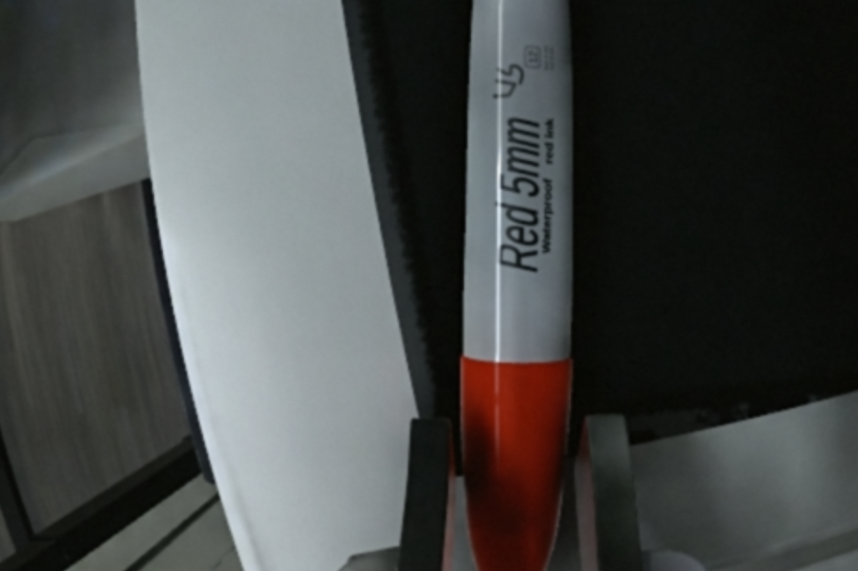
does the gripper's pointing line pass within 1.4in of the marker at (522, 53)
No.
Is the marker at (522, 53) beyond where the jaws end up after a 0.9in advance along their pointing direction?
Yes.
